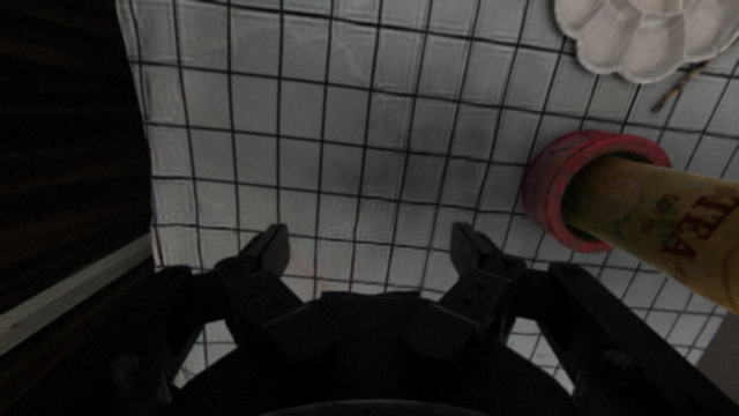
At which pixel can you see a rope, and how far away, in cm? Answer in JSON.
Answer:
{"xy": [695, 71], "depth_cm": 24.0}

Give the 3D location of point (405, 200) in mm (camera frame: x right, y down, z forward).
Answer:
(36, -7, 279)

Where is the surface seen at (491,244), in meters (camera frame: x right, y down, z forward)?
(0.055, 0.016, 0.128)

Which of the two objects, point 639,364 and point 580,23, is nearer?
point 639,364

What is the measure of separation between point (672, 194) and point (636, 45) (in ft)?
0.495

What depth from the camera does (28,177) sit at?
318 millimetres

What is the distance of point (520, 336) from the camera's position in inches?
13.26

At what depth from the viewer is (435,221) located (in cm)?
28.8

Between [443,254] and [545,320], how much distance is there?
199 mm

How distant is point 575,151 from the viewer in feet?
0.750

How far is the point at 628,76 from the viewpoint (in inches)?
9.26

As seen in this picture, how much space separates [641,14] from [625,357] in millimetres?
287

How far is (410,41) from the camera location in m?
0.234

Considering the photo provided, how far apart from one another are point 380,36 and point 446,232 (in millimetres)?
189

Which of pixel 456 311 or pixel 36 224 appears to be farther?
pixel 36 224

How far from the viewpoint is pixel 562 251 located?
30.2 cm

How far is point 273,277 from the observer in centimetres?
8.6

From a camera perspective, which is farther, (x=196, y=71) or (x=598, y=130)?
(x=598, y=130)
